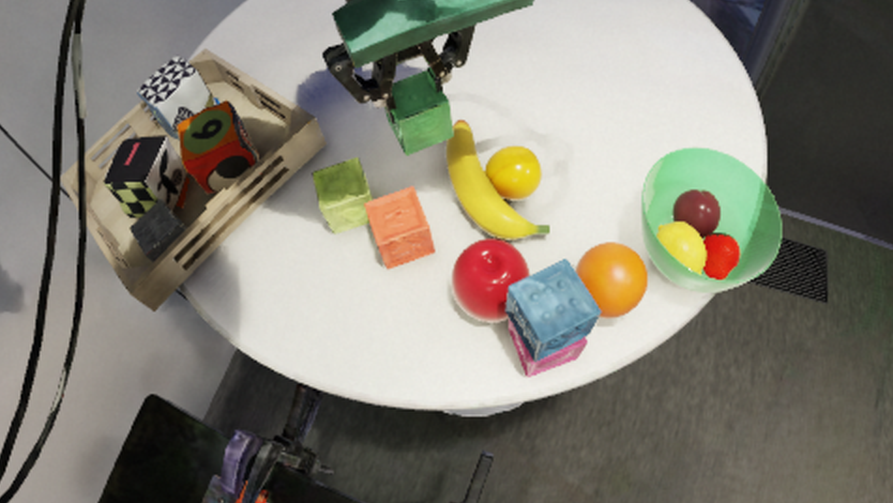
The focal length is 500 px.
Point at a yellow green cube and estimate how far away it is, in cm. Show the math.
Pixel: (351, 188)
Endpoints: (333, 165), (354, 228)
Size in the image = √((354 - 333)² + (228 - 165)²) = 66 px
True size ≈ 7.3 cm
Depth = focal length · true size / size in the image = 500 · 7.3 / 66 = 55.3 cm
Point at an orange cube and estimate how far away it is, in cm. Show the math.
Pixel: (409, 228)
Endpoints: (389, 195), (412, 260)
Size in the image = √((412 - 389)² + (260 - 195)²) = 69 px
True size ≈ 7.2 cm
Depth = focal length · true size / size in the image = 500 · 7.2 / 69 = 52.2 cm
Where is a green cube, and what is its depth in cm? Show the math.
Pixel: (417, 122)
Endpoints: (405, 78), (432, 145)
Size in the image = √((432 - 405)² + (145 - 78)²) = 72 px
True size ≈ 7.3 cm
Depth = focal length · true size / size in the image = 500 · 7.3 / 72 = 50.7 cm
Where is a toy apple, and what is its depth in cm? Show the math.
Pixel: (475, 265)
Endpoints: (468, 315), (506, 242)
Size in the image = √((506 - 468)² + (315 - 242)²) = 82 px
True size ≈ 7.5 cm
Depth = focal length · true size / size in the image = 500 · 7.5 / 82 = 45.7 cm
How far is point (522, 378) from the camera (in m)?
0.446
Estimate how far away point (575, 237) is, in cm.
51.5
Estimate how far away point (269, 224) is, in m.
0.568
